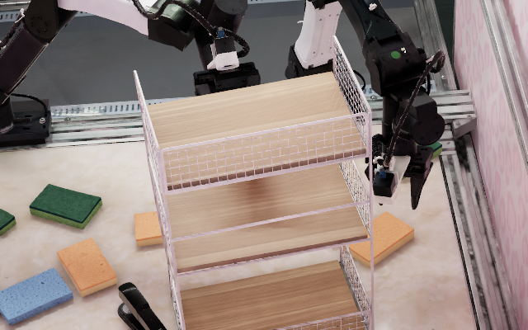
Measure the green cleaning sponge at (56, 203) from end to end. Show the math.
Actual size ≈ 11.7 cm
Edges: (35, 198), (95, 214)
Size in the image = √((95 - 35)² + (214 - 198)²) = 62 px
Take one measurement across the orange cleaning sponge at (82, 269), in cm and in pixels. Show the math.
Actual size ≈ 7.0 cm
Edges: (70, 277), (104, 256)
Size in the image = √((104 - 70)² + (277 - 256)²) = 40 px
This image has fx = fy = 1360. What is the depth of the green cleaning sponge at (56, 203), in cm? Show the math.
Distance = focal length × actual size / size in the image = 1360 × 11.7 / 62 = 256.6 cm
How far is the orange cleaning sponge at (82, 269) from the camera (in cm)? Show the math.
Distance = focal length × actual size / size in the image = 1360 × 7.0 / 40 = 238.0 cm
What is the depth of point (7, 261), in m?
2.39
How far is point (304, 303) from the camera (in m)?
2.25
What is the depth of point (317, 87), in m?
2.04
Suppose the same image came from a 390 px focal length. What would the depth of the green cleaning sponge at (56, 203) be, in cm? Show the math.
Distance = focal length × actual size / size in the image = 390 × 11.7 / 62 = 73.6 cm
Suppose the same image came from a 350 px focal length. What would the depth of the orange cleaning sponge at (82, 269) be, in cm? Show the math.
Distance = focal length × actual size / size in the image = 350 × 7.0 / 40 = 61.2 cm
